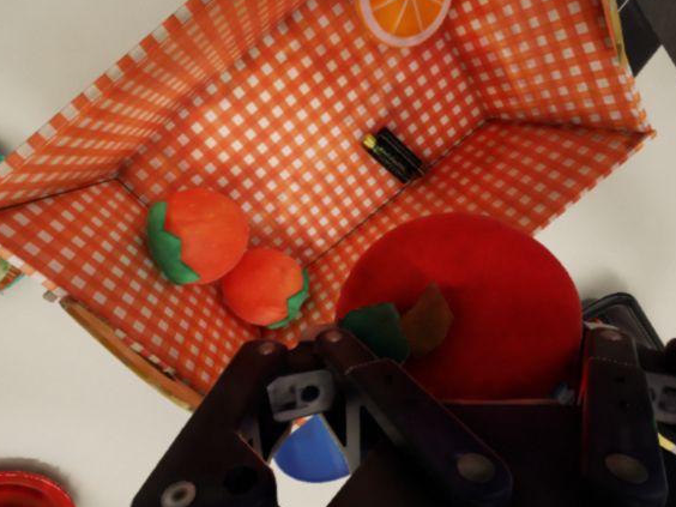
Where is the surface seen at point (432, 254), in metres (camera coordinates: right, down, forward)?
(0.027, 0.000, 0.120)

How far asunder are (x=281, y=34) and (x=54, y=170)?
142 mm

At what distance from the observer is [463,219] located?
0.431ft

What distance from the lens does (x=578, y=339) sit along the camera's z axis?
120 mm

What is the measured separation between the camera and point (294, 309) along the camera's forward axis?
265 mm

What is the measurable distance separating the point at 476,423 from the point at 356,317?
4.6 cm

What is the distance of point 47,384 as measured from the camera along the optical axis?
0.290 metres

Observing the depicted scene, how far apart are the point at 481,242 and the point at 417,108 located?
19.1 cm

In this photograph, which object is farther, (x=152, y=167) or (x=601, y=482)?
(x=152, y=167)

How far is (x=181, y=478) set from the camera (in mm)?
75

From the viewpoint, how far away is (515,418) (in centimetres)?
9.1

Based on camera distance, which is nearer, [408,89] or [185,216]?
[185,216]

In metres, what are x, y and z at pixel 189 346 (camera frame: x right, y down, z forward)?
(-0.076, 0.048, 0.220)

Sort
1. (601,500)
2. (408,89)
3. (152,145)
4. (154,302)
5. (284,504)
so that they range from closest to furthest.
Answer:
(601,500) < (154,302) < (152,145) < (408,89) < (284,504)

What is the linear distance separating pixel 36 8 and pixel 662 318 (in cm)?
57.2

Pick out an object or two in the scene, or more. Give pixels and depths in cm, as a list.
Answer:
- round red-orange toy [205, 223]: 22.1 cm
- battery [409, 161]: 28.6 cm

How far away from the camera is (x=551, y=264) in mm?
123

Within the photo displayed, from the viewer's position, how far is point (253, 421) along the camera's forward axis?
0.097 m
